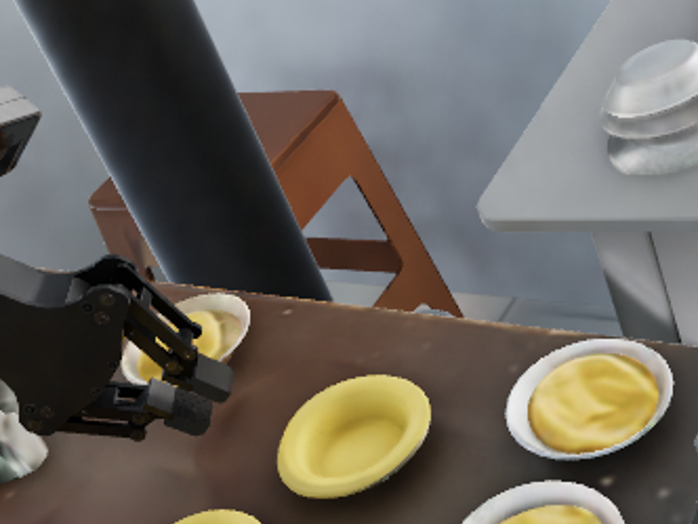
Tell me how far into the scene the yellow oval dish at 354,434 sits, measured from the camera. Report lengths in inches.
From where the picture was taken, the yellow oval dish at 354,434 is about 24.4 in away.
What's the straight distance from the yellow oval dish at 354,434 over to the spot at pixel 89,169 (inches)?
The distance from the yellow oval dish at 354,434 to the spot at pixel 89,169 is 66.2 in.
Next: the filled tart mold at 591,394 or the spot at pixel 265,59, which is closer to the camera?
Of the spot at pixel 265,59 and the filled tart mold at 591,394, the one nearer the lens is the filled tart mold at 591,394.
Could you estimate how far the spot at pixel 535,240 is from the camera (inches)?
The camera's distance to the spot at pixel 535,240 comes out to 76.4 in.
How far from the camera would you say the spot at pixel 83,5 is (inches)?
The z-distance from the camera to the spot at pixel 83,5 is 39.6 in.
